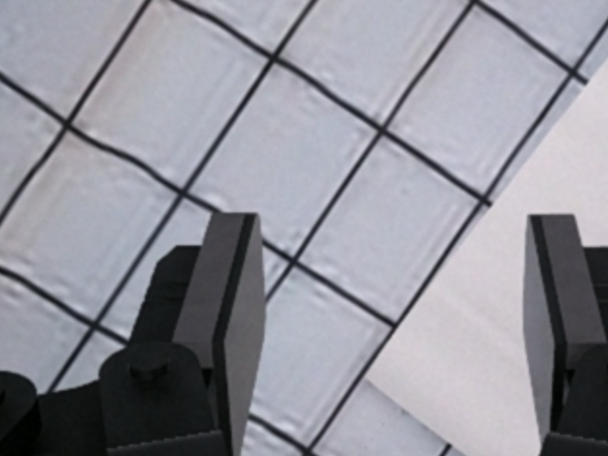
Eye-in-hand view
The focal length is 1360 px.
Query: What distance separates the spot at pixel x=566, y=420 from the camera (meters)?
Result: about 0.153 meters
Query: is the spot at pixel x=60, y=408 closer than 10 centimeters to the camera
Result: no
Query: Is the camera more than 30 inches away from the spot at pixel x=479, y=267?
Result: no
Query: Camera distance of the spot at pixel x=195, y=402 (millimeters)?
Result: about 159 millimeters
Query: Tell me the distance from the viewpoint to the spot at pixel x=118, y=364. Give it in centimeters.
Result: about 16.7 centimeters
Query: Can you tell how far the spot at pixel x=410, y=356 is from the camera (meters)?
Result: about 0.417 meters
